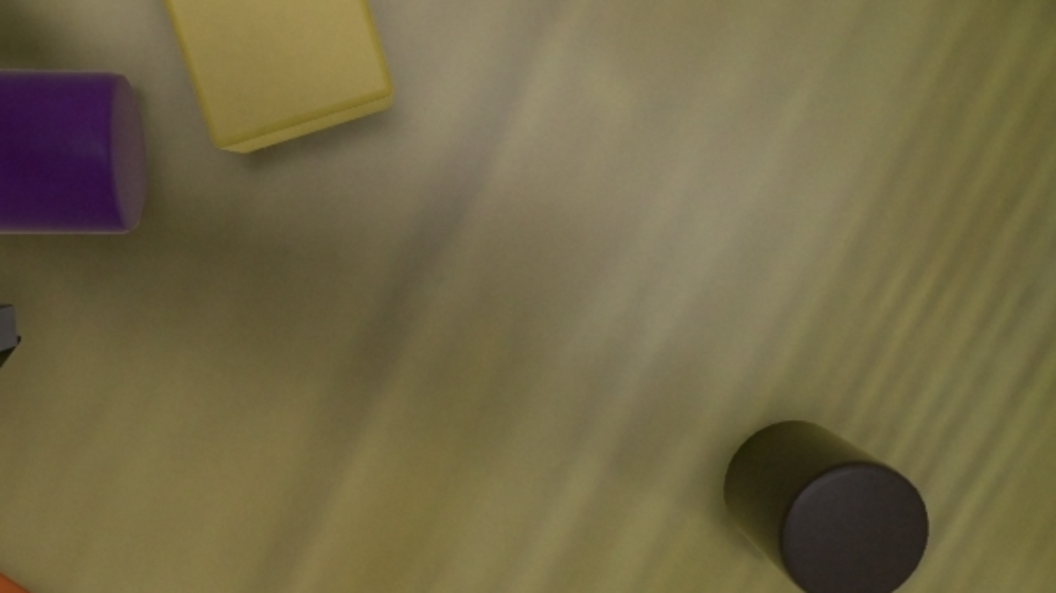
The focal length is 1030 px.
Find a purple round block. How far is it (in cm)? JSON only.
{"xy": [87, 145], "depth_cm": 16.9}
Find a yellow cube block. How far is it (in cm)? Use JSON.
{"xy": [271, 20], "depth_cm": 16.4}
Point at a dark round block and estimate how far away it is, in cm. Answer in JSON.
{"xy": [785, 470], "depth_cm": 19.2}
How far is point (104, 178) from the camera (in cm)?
17.1
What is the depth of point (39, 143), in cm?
16.8
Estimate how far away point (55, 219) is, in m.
0.176
